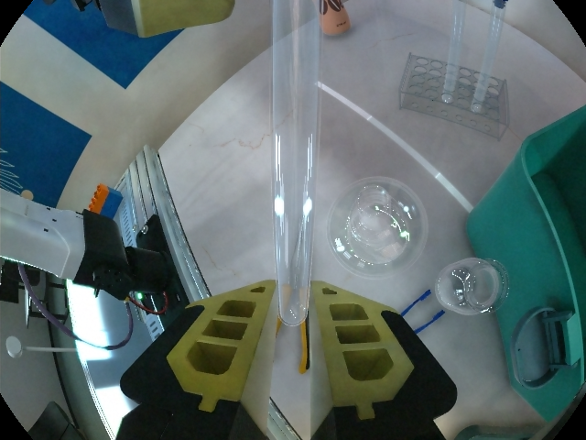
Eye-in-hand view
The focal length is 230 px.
line length point 473,148 to the clear test tube rack at 414,84: 96mm
the clear test tube rack at 414,84 depth value: 206mm
the clear round container at 394,218 z distance from camera: 156mm
closer to viewer point 41,142 vs the small clear container at 455,284: the small clear container at 455,284
distance from camera to point 281,416: 214mm
camera depth of point 530,236: 82mm
